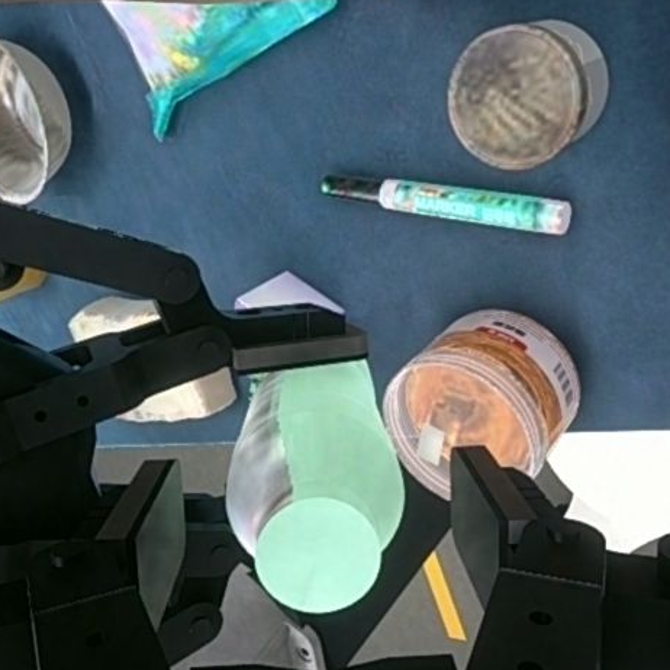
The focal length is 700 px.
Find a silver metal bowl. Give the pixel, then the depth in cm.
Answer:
[2, 96], 56.5 cm

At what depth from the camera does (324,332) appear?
185 millimetres

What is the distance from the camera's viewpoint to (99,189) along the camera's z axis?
1.808ft

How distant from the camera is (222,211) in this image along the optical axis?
478 millimetres

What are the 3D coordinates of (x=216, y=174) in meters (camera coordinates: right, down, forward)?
(-0.080, -0.109, 0.467)

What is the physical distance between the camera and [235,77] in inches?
16.60

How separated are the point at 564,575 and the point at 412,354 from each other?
335 mm

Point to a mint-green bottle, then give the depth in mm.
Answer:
(274,432), 142 mm

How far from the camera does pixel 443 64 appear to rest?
1.119 feet

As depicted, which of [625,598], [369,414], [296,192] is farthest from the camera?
[296,192]

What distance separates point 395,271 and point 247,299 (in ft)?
0.304

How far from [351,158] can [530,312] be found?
0.132 metres

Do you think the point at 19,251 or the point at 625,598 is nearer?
the point at 625,598

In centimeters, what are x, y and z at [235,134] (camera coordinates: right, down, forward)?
(-6.4, -12.9, 44.1)

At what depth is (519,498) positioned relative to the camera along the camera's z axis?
124 millimetres

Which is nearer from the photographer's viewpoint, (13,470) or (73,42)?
(13,470)

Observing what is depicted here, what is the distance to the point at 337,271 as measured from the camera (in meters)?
0.440

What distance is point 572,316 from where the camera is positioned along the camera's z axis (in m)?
0.359

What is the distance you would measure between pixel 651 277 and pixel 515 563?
0.864 ft
